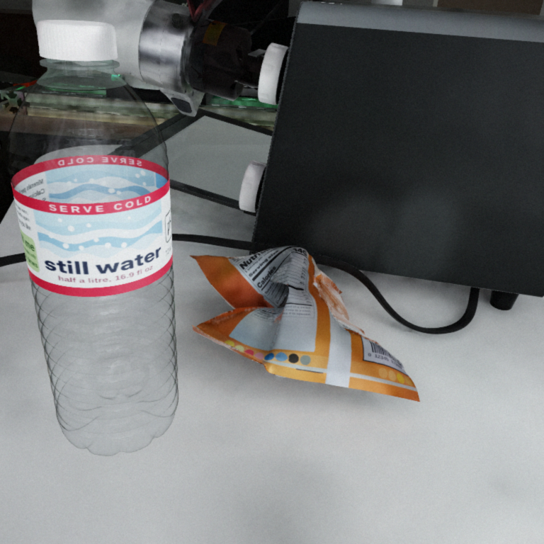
Report the depth value at the clear water bottle @ x=116, y=256. Don't use digits.
Answer: two hundred millimetres
What depth does the camera see point x=8, y=219 at? Don't use digits.
Answer: four hundred ninety-four millimetres
How far apart are the oven power cord @ x=334, y=262 and point x=8, y=219 in real space, point to point? Don't use digits.
Answer: three hundred twenty-six millimetres
How far off is the orange packet @ x=304, y=331 from whoever took this picture? Don't use digits.
Answer: two hundred seventy-eight millimetres
How far does the camera sit from point x=527, y=110? Don't use digits.
Answer: three hundred nineteen millimetres
Quick one: depth of the oven power cord @ x=334, y=262? Don't use digits.
Answer: three hundred eighty-six millimetres
